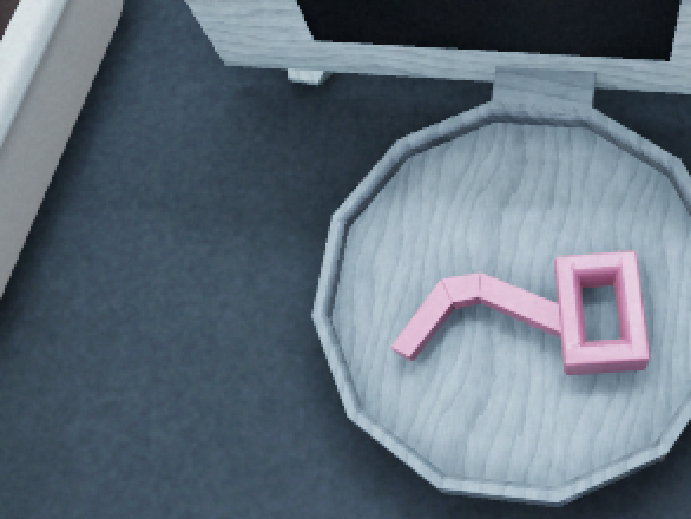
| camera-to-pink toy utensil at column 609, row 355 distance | 228 mm |
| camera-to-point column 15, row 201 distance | 300 mm |
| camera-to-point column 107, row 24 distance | 329 mm |
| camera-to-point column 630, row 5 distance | 232 mm |
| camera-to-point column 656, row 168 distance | 254 mm |
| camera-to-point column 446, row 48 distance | 268 mm |
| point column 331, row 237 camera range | 264 mm |
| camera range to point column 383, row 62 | 283 mm |
